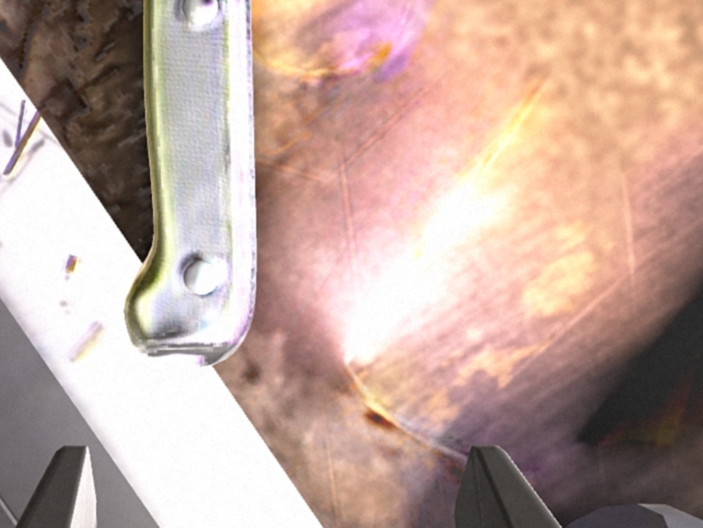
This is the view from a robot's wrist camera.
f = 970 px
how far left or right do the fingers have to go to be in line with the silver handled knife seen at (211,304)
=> 0.3 inches to the left
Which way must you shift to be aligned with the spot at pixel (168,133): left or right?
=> left
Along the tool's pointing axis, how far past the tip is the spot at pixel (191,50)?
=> 2.9 inches
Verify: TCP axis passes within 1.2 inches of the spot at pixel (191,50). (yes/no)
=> yes
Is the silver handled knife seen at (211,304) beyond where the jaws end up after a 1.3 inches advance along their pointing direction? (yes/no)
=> yes
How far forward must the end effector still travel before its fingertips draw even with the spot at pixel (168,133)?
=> 2.6 inches
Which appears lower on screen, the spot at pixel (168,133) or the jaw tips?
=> the jaw tips
